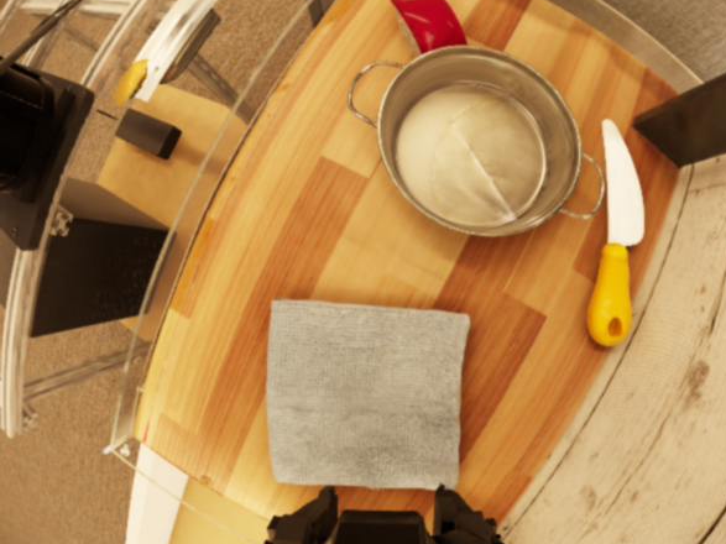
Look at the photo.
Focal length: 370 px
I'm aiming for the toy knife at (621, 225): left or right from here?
right
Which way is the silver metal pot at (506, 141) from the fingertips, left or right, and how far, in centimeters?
6.5 centimeters to the right
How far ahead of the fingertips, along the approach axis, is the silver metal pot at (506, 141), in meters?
0.013 meters
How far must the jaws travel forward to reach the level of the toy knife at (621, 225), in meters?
0.010 meters
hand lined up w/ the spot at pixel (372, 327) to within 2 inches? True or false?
false
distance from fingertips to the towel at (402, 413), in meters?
0.048 meters
